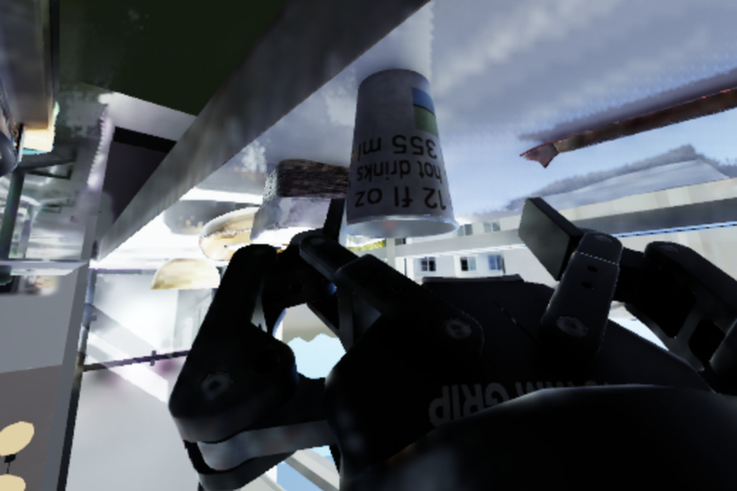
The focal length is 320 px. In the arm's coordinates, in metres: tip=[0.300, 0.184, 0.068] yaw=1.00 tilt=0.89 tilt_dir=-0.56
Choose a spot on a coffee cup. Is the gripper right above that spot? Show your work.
Coffee cup: at (404, 114)
Spot straight below the gripper: (417, 21)
Gap right in the picture ≈ -0.006 m
Gap up in the picture ≈ -0.039 m
Picture right, in the arm's axes = (cos(yaw), sin(yaw)) = (cos(1.00), sin(1.00)) = (0.540, 0.841)
Picture up, in the arm's axes = (-sin(yaw), cos(yaw)) = (-0.841, 0.540)
Move = gap right * picture right + gap up * picture up = -0.006 * (0.540, 0.841) + (-0.039) * (-0.841, 0.540) = (0.030, -0.026) m
Target = tip + move = (0.300, 0.184) + (0.030, -0.026) = (0.330, 0.158) m
Length of the move = sqrt(0.030^2 + (-0.026)^2) = 0.040 m
Lined up (within 0.02 m)? 0.040 >= 0.02, so no
